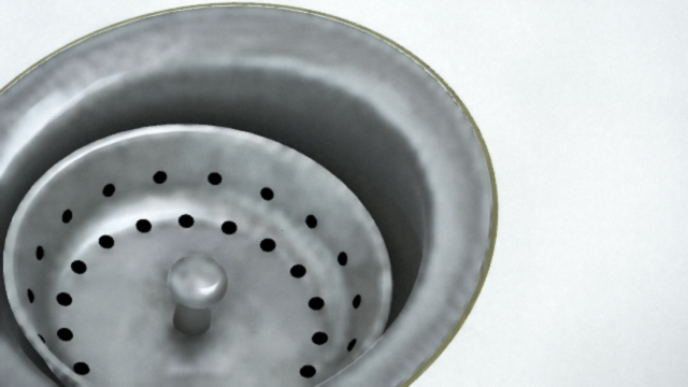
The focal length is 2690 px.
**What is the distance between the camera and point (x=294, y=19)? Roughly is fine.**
0.57 m.

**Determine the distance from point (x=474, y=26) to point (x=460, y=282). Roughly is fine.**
0.07 m.

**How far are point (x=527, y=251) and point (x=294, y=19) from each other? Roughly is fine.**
0.08 m.

